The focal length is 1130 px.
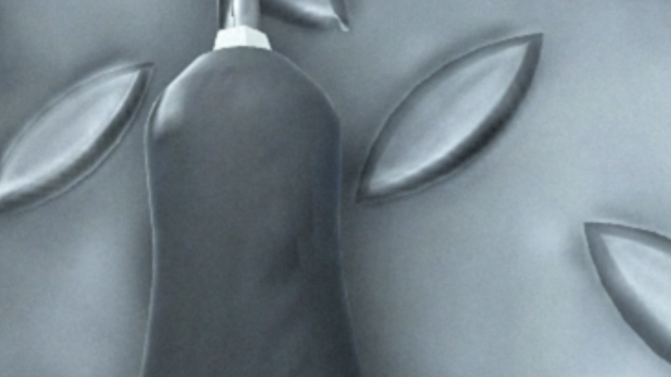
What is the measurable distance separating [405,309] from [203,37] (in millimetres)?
44

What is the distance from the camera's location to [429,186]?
130 millimetres

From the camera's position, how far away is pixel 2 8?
152mm

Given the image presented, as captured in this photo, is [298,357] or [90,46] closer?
[298,357]

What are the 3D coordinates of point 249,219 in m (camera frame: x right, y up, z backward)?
(-0.008, -0.003, -0.110)

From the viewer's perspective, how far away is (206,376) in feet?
0.336

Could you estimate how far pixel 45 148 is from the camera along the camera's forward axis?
14.1 cm

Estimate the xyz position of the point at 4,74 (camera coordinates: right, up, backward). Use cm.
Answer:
(-4.4, 1.5, -14.8)

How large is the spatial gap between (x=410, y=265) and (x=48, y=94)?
0.176 ft

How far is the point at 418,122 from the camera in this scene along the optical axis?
0.131 meters

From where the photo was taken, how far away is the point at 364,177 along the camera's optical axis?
132mm

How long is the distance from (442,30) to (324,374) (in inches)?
1.96

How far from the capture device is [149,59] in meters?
0.144

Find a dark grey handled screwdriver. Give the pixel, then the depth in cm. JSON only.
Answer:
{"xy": [234, 350], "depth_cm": 10.3}

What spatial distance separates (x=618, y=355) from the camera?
0.119m

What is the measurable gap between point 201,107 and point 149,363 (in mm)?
26

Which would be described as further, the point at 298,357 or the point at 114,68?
the point at 114,68
